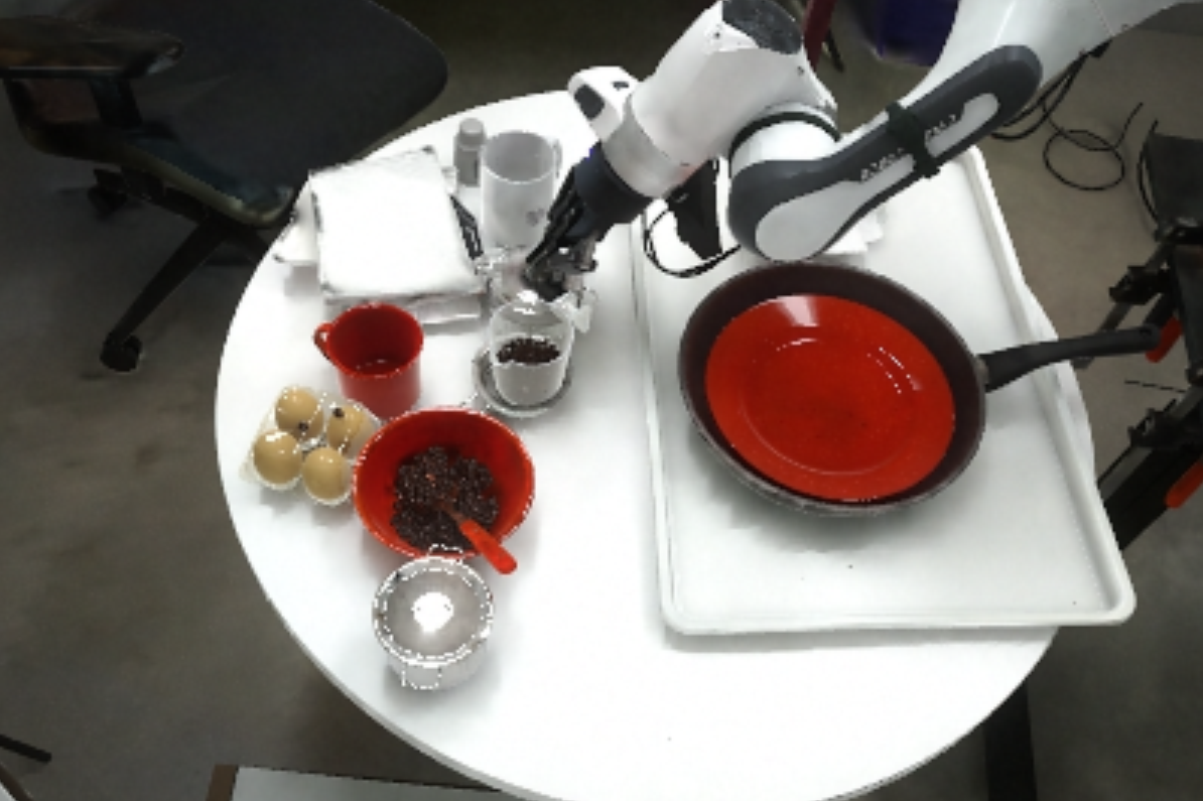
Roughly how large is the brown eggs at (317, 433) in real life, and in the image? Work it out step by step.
Real size ≈ 10.0 cm
Opposite edges: (291, 495), (335, 394)
Size in pixels = √((335 − 291)² + (495 − 394)²) = 110 px
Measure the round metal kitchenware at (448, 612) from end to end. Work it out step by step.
Real size ≈ 9.8 cm
Opposite edges: (371, 612), (491, 612)
Size in pixels = 491 − 371 = 120 px
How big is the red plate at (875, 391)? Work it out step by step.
Real size ≈ 25.4 cm
Opposite edges: (708, 398), (951, 398)
Size in pixels = 951 − 708 = 243 px
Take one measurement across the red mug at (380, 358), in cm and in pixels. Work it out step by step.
Real size ≈ 8.9 cm
Opposite edges: (338, 380), (422, 338)
Size in pixels = √((422 − 338)² + (380 − 338)²) = 94 px
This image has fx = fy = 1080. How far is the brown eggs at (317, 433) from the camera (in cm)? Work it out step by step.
Distance = focal length × real size / size in pixels = 1080 × 10.0 / 110 = 98.2 cm
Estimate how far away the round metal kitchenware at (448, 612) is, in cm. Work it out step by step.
Distance = focal length × real size / size in pixels = 1080 × 9.8 / 120 = 88.2 cm
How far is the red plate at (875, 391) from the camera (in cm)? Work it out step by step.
Distance = focal length × real size / size in pixels = 1080 × 25.4 / 243 = 112.9 cm
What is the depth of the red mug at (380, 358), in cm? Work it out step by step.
Distance = focal length × real size / size in pixels = 1080 × 8.9 / 94 = 102.3 cm
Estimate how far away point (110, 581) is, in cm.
171.0
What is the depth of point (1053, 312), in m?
2.21
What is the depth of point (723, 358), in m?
1.11
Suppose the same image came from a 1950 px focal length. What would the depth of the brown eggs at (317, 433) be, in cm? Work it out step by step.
Distance = focal length × real size / size in pixels = 1950 × 10.0 / 110 = 177.3 cm
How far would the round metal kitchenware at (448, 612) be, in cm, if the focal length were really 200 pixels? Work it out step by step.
Distance = focal length × real size / size in pixels = 200 × 9.8 / 120 = 16.3 cm
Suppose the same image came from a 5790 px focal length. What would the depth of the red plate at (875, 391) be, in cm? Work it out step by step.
Distance = focal length × real size / size in pixels = 5790 × 25.4 / 243 = 605.2 cm
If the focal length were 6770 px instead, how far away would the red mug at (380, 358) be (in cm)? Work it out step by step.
Distance = focal length × real size / size in pixels = 6770 × 8.9 / 94 = 641.0 cm
